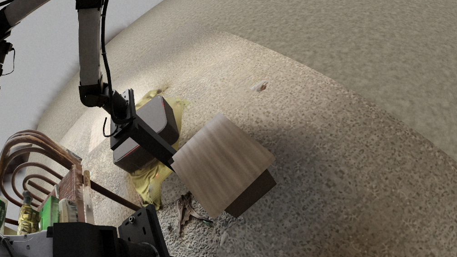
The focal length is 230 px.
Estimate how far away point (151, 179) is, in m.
0.91
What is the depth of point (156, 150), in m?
0.70
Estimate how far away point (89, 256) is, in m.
0.20
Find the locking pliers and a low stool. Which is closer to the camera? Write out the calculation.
Locking pliers: at (184, 203), depth ≈ 80.1 cm
Low stool: at (230, 154), depth ≈ 62.0 cm
Compare the depths: 62.0 < 80.1
Closer: low stool
